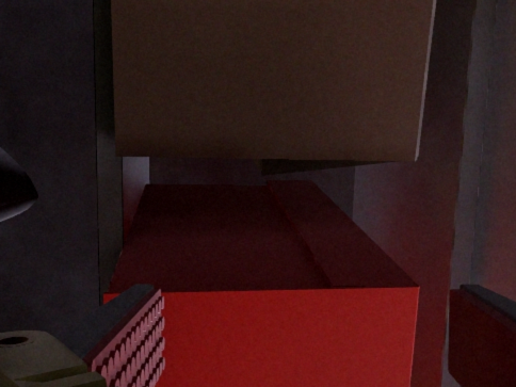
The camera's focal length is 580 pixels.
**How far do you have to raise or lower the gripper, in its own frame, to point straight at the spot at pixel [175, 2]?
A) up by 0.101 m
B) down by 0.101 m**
A

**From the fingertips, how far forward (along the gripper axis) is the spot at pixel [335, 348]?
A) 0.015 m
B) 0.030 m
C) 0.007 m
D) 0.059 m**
D

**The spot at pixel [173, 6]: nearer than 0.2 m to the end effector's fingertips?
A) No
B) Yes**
B

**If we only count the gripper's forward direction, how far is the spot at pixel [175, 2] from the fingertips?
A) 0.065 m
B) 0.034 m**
A

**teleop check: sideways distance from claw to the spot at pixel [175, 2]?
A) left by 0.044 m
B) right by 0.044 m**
A

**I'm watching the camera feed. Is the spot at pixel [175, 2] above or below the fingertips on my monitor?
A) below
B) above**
B

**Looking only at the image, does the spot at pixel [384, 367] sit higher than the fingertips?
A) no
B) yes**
A

